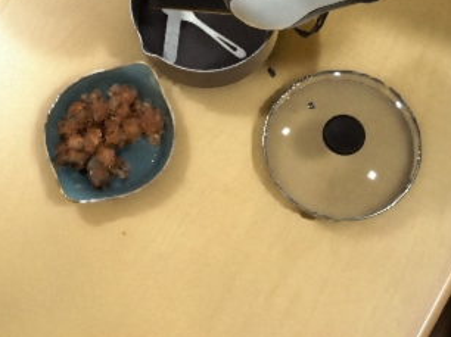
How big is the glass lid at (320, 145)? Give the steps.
Real size ≈ 20.6 cm
Edge pixels: (262, 145), (421, 145)
Apparent size = 421 - 262 = 159 px
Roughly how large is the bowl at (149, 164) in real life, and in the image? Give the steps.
Real size ≈ 18.2 cm
Edge pixels: (45, 155), (172, 113)
Apparent size = √((172 - 45)² + (155 - 113)²) = 134 px
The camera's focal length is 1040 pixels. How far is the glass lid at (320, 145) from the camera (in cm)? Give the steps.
Depth = focal length · real size / apparent size = 1040 · 20.6 / 159 = 134.7 cm
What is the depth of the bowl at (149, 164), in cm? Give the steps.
Depth = focal length · real size / apparent size = 1040 · 18.2 / 134 = 141.3 cm
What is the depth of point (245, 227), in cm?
138.8
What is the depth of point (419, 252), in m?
1.350
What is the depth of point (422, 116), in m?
1.406
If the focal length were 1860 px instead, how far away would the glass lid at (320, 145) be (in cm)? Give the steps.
Depth = focal length · real size / apparent size = 1860 · 20.6 / 159 = 241.0 cm
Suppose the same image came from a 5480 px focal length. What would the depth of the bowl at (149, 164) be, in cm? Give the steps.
Depth = focal length · real size / apparent size = 5480 · 18.2 / 134 = 744.3 cm
